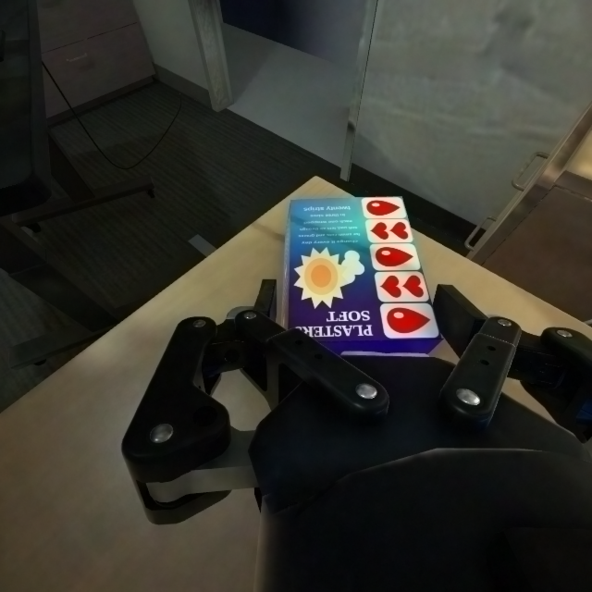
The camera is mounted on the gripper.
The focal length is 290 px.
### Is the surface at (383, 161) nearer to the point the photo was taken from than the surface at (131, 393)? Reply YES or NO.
NO

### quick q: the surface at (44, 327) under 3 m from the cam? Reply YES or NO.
YES

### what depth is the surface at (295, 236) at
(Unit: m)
0.176 m

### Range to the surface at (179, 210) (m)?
1.297 m

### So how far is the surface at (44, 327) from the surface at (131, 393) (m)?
1.146 m

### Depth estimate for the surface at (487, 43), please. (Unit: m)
0.761 m

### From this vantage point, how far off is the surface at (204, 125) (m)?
1.650 m

